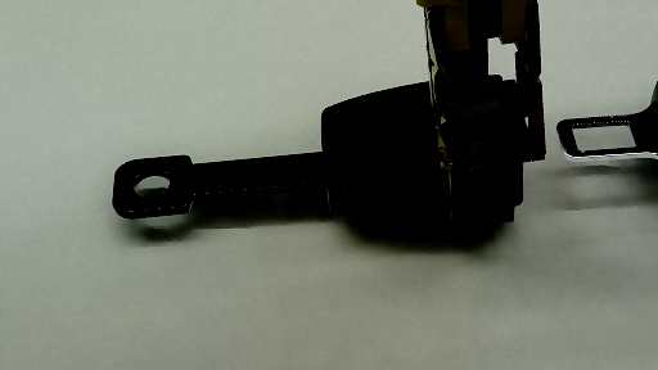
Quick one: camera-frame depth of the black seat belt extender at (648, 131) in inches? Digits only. 17.3
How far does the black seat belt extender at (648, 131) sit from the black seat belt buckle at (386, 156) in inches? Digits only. 4.2
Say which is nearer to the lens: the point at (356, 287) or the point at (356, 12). point at (356, 287)
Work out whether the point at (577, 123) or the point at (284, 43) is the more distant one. point at (284, 43)
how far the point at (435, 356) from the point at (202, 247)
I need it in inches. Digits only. 4.0
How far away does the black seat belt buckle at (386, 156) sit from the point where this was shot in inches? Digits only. 16.5
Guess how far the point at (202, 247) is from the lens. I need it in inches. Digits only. 17.2
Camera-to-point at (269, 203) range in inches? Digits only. 17.8
